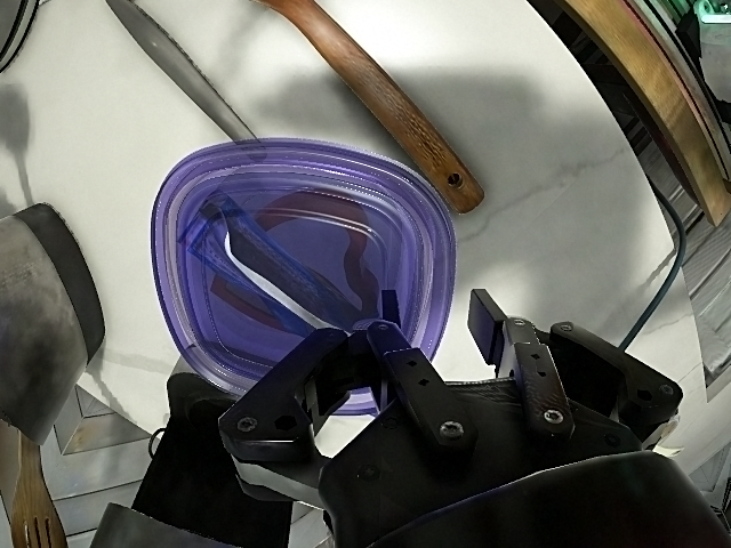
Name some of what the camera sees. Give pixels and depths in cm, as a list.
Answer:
- brown wooden spoon [425, 151]: 19.3 cm
- slotted wooden spoon [31, 449]: 18.0 cm
- blue packet [278, 296]: 17.0 cm
- metal utensil [137, 26]: 14.6 cm

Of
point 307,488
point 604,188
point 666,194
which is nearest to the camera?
point 307,488

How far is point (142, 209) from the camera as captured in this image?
0.23m

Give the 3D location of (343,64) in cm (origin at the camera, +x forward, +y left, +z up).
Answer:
(16.9, 1.3, 11.9)

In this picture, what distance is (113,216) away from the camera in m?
0.23

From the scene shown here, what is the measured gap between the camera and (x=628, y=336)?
242 millimetres

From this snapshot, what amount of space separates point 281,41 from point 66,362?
0.32 metres

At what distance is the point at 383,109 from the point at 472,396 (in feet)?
0.53

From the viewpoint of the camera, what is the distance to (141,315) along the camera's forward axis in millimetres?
279

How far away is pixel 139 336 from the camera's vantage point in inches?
11.54

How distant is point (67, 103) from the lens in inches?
6.87

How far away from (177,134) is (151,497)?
12.26 inches

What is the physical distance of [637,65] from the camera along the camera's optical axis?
0.981 ft

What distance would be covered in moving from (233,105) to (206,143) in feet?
0.11

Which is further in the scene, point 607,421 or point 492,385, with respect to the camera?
point 492,385

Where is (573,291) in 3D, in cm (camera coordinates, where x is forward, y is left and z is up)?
(25.8, -18.0, -1.5)

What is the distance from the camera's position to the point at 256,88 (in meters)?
0.18

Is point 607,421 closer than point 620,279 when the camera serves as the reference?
Yes
